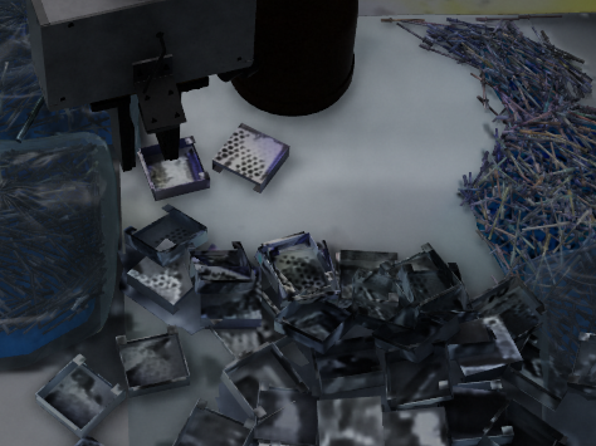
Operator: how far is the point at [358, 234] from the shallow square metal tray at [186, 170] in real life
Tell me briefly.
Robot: Looks like 0.138 metres.
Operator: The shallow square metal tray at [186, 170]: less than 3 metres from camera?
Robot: Yep.
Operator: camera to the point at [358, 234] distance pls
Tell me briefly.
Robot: 1.198 metres or so.
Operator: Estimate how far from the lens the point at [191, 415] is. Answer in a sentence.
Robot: The depth is 1.091 metres.
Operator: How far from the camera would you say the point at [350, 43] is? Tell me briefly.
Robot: Approximately 1.228 metres.
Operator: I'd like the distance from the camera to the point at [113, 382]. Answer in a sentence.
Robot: That's 1.114 metres.
